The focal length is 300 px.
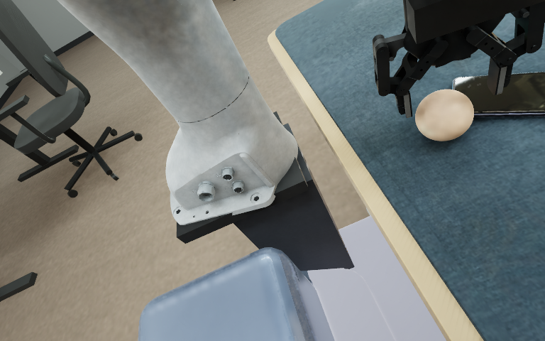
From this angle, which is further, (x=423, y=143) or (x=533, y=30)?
(x=423, y=143)

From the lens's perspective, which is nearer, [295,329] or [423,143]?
[295,329]

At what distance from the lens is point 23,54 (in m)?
1.49

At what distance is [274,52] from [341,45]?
0.17m

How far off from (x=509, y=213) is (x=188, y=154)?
365mm

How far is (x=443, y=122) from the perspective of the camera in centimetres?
34.1

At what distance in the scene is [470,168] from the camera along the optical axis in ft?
1.13

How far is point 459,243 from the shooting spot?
0.992 ft

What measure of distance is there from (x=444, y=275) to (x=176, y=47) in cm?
33.5

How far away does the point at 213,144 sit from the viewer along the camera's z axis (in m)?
0.36

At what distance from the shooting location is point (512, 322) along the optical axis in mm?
250

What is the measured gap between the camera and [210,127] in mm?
345

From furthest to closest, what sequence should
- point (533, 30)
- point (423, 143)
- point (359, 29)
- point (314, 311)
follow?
point (359, 29), point (423, 143), point (314, 311), point (533, 30)

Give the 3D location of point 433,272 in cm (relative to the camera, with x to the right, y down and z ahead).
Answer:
(16.4, 10.4, 30.1)

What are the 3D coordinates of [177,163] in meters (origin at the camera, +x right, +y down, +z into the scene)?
(-0.128, -0.009, 0.398)

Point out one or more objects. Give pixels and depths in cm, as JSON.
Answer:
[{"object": "beige egg-shaped ball", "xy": [451, 107], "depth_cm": 33.6}]

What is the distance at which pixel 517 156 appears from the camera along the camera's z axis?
0.33 metres

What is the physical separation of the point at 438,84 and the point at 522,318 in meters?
0.32
